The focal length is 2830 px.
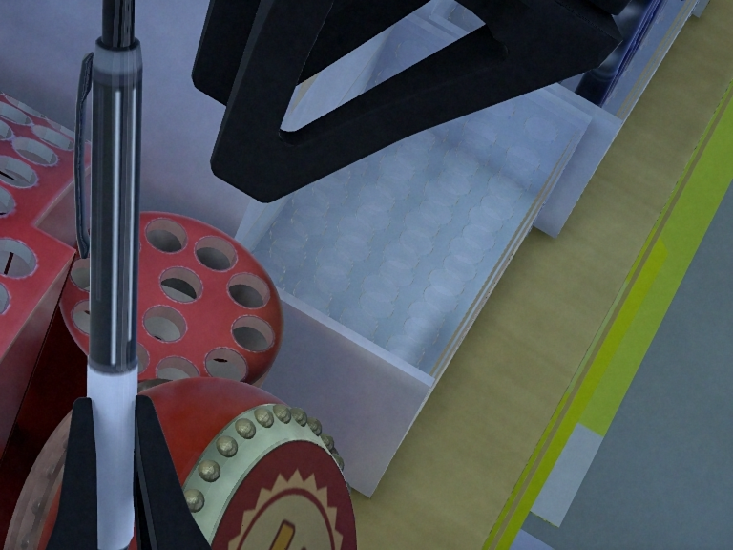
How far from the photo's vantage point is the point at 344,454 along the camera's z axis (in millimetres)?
948

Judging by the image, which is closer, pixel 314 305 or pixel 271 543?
pixel 271 543

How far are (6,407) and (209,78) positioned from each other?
0.766 ft

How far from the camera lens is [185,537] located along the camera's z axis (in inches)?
22.19

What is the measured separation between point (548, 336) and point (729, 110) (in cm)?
126.7

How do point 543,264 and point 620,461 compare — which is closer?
point 543,264

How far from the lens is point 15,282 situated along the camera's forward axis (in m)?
0.744

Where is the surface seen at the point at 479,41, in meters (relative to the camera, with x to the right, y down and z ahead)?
(0.022, -0.044, 0.538)

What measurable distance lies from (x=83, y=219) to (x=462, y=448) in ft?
1.406

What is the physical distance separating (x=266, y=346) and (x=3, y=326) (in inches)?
5.59

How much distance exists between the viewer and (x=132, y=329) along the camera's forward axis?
1.906 feet

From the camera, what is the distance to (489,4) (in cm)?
52.5

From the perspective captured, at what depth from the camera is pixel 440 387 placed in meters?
0.997

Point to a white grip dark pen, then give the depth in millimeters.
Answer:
[113,354], 582 millimeters

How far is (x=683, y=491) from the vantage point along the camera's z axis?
79.30 inches

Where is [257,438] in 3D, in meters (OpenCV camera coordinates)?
(-0.029, 0.044, 0.756)

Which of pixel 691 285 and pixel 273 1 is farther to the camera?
pixel 691 285

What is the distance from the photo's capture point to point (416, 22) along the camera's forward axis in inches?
39.72
